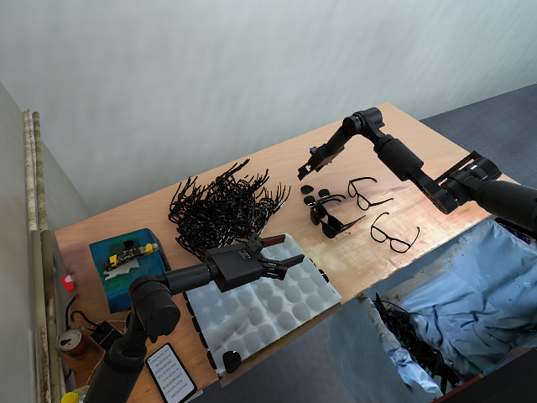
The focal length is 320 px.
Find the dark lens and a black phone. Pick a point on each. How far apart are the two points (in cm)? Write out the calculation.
Dark lens: at (231, 367), depth ≈ 82.4 cm
Black phone: at (176, 388), depth ≈ 84.6 cm
Offset in the image plane ≈ 16.3 cm
Depth offset = 84.6 - 82.4 = 2.2 cm
Total distance = √(offset in the image plane² + depth offset²) = √(16.3² + 2.2²) = 16.4 cm
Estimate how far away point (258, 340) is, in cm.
87.1
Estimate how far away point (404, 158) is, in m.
0.814
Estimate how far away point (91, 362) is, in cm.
89.4
